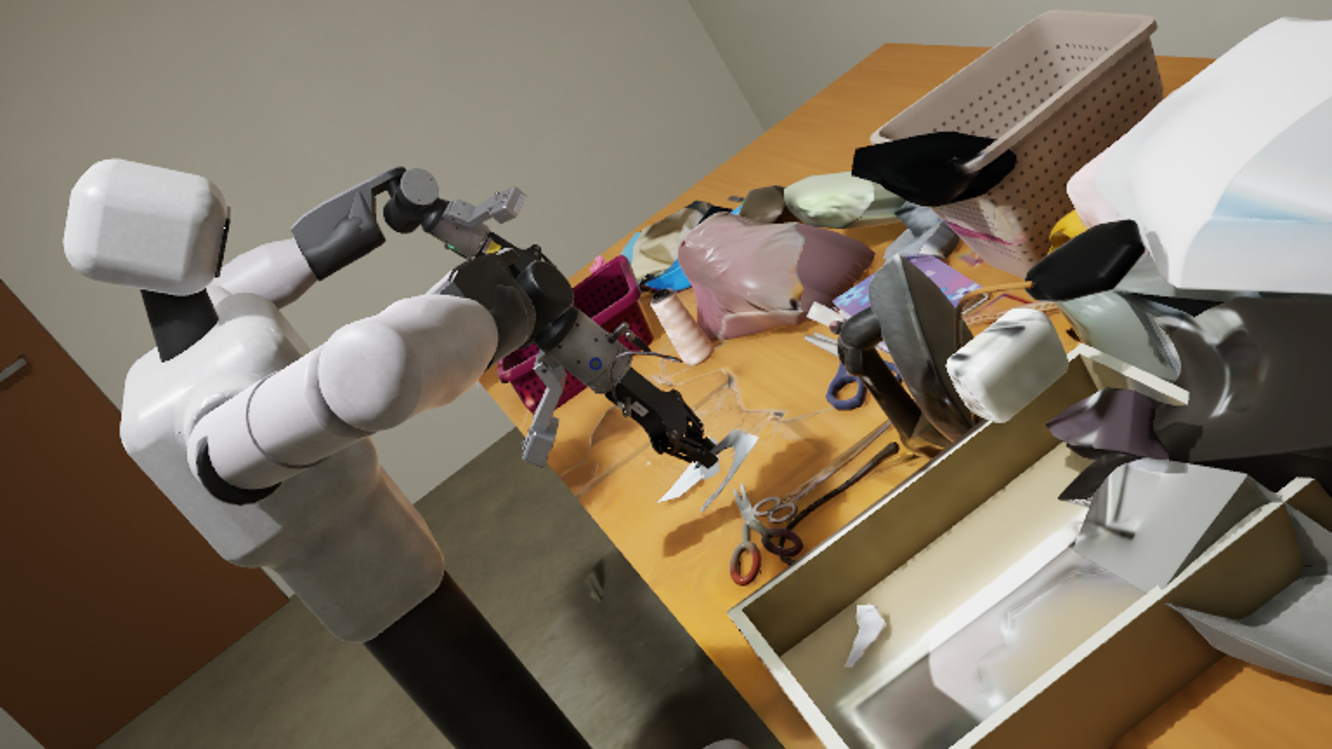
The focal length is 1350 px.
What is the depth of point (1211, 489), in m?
1.018
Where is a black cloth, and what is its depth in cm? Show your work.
Pixel: (918, 179)
Endpoints: (928, 133), (940, 206)
Apparent size = sqrt((940 - 928)^2 + (206 - 133)^2) = 74 px
True size ≈ 8.6 cm
Depth = focal length * true size / apparent size = 1350 * 8.6 / 74 = 156.9 cm
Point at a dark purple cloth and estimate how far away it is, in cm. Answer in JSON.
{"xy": [1102, 427], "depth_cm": 110.4}
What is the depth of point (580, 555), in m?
3.356
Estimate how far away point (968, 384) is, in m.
1.206
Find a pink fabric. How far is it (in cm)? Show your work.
Pixel: (746, 259)
Endpoints: (690, 283), (866, 246)
Apparent size = sqrt((866 - 690)^2 + (283 - 246)^2) = 180 px
True size ≈ 25.4 cm
Depth = focal length * true size / apparent size = 1350 * 25.4 / 180 = 190.5 cm
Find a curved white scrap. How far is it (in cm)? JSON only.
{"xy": [737, 441], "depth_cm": 143.8}
